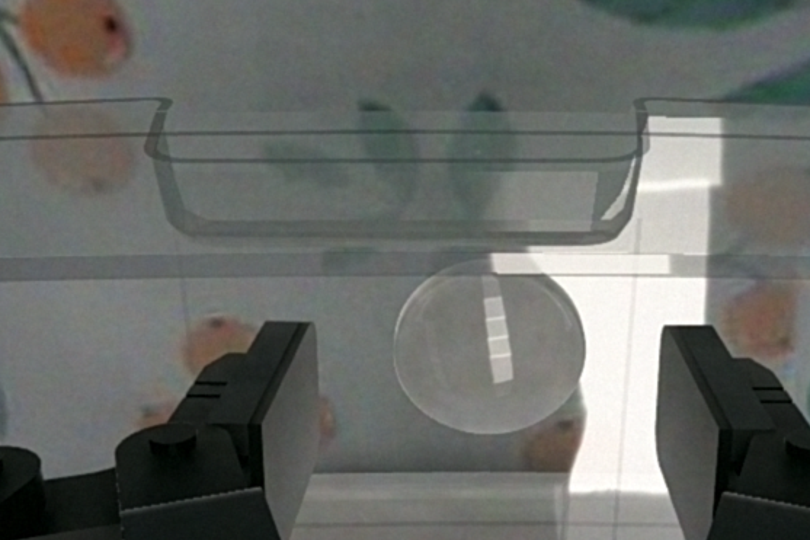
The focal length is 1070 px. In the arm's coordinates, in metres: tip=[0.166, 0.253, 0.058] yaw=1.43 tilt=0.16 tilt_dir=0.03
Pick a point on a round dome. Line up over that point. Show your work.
Round dome: at (521, 344)
Spot straight below the gripper: (485, 358)
Offset right in the image ~ 0.006 m
Offset up in the image ~ 0.002 m
Image right, in the arm's axes = (cos(yaw), sin(yaw)) = (cos(1.43), sin(1.43)) = (0.140, 0.990)
Image up, in the arm's axes = (-sin(yaw), cos(yaw)) = (-0.990, 0.140)
Move = offset right * image right + offset up * image up = 0.006 * (0.140, 0.990) + 0.002 * (-0.990, 0.140) = (-0.001, 0.006) m
Target = tip + move = (0.166, 0.253) + (-0.001, 0.006) = (0.165, 0.259) m
Length of the move = sqrt((-0.001)**2 + 0.006**2) = 0.006 m
Lined up before the move (within 0.02 m)? 0.006 < 0.02, so yes
